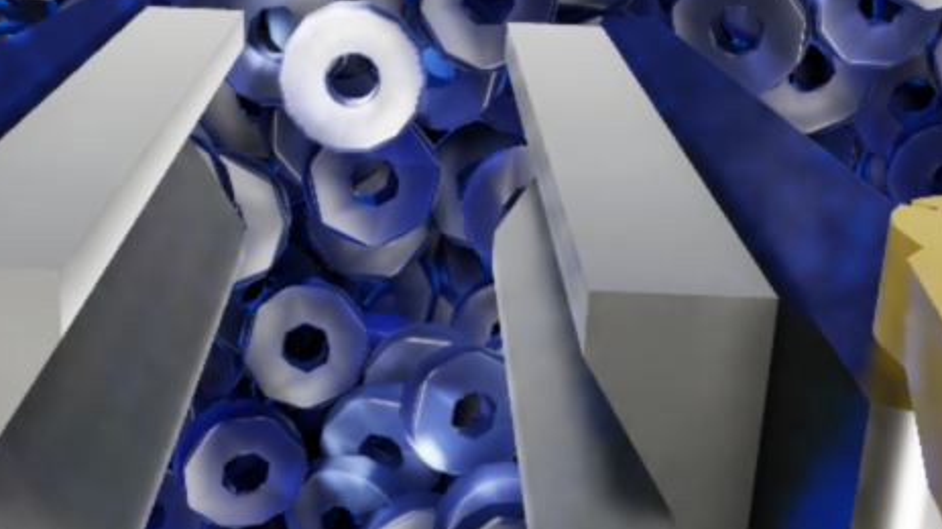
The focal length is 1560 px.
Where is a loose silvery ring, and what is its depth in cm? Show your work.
Location: (401, 57)
Edge pixels: (286, 42), (420, 109)
Apparent span = √((420 - 286)² + (109 - 42)²) = 150 px
Physical span ≈ 1.5 cm
Distance = focal length · physical span / apparent span = 1560 · 1.5 / 150 = 15.6 cm
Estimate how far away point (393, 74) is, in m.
0.154
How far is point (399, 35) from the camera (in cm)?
15.3
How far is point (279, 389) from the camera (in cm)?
17.7
